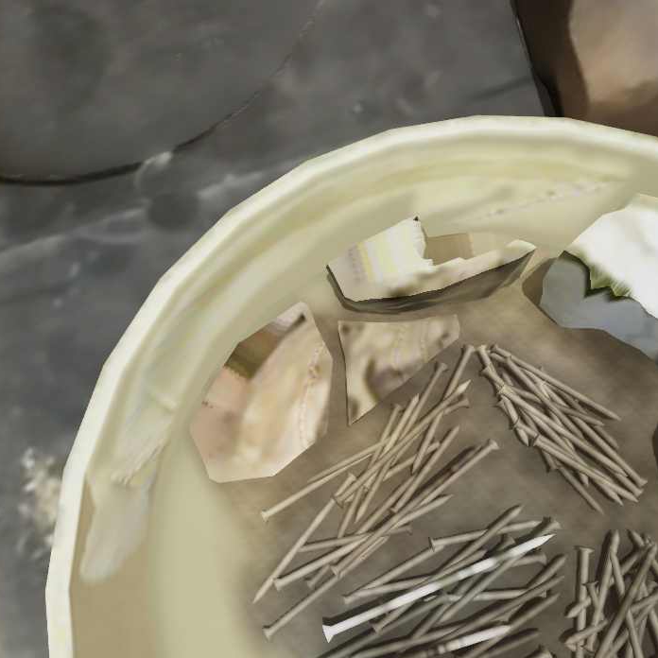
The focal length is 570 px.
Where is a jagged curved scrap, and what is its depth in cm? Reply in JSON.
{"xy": [483, 259], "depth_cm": 18.8}
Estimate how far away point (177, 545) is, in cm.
18.4
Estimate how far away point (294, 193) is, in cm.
17.0
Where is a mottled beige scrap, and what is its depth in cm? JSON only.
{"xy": [267, 377], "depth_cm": 19.4}
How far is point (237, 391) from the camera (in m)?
0.193
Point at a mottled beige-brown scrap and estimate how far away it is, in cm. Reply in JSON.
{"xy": [381, 343], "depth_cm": 20.1}
